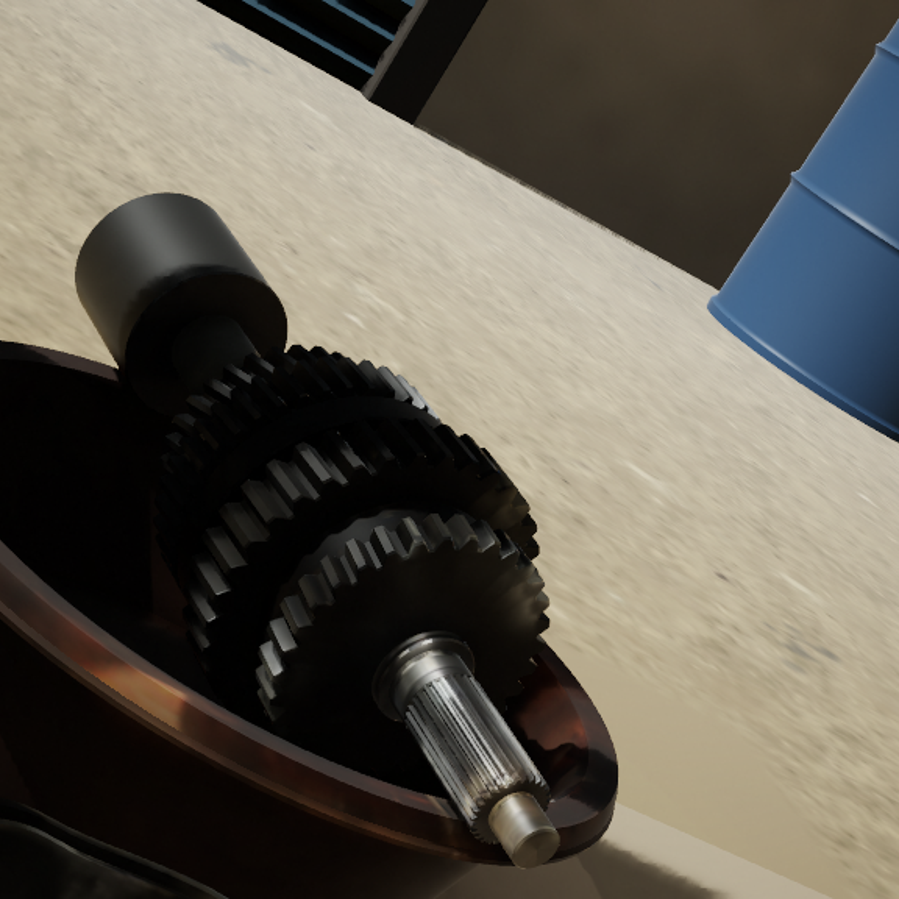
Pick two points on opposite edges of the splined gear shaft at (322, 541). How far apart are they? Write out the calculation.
Real size ≈ 17.0 cm
Edge pixels: (205, 675), (436, 413)
Size in pixels = sqrt((436 - 205)^2 + (675 - 413)^2) = 349 px
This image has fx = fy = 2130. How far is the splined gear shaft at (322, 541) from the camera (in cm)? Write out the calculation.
Depth = focal length * real size / size in pixels = 2130 * 17.0 / 349 = 103.8 cm
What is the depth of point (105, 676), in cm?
88.7
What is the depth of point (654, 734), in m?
1.62
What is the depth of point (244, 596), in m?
0.99
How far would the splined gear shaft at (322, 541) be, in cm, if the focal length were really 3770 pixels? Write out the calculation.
Depth = focal length * real size / size in pixels = 3770 * 17.0 / 349 = 183.6 cm
